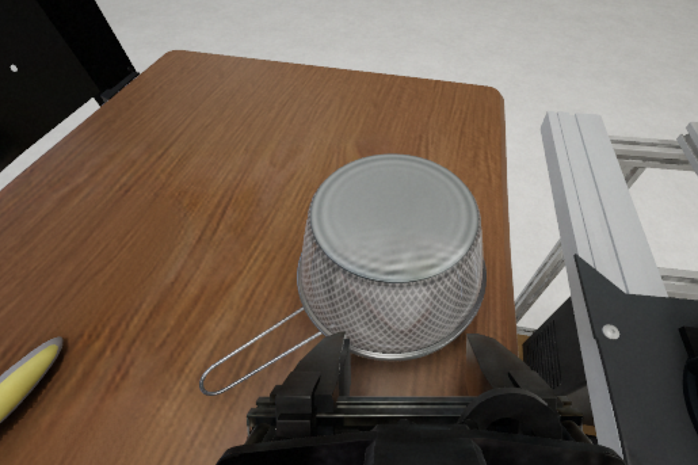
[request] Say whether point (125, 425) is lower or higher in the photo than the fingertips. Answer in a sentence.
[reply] Point (125, 425) is lower in the photo.
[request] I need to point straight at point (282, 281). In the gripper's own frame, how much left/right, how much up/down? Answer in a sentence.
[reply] Move 8.2 centimetres left and 1.8 centimetres up.
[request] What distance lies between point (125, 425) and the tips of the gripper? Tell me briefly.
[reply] About 15.7 centimetres straight-line.
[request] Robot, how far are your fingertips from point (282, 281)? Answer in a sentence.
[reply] Distance is 11.8 centimetres.
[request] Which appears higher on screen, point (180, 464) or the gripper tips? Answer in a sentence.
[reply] In the frame, the gripper tips appear higher than point (180, 464).
